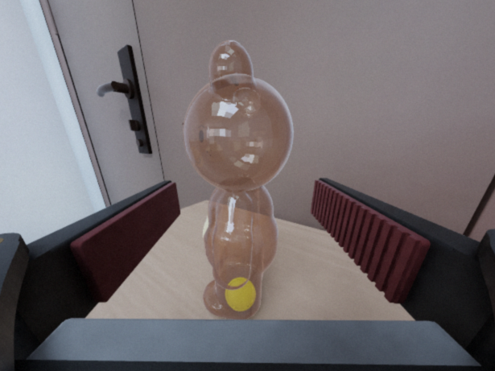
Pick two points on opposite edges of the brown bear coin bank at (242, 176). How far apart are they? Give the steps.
Actual size ≈ 16.8 cm
Endpoints: (226, 40), (259, 307)
Size in pixels = √((259 - 226)² + (307 - 40)²) = 269 px
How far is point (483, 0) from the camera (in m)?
0.15
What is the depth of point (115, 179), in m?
0.87
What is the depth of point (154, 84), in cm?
46.4
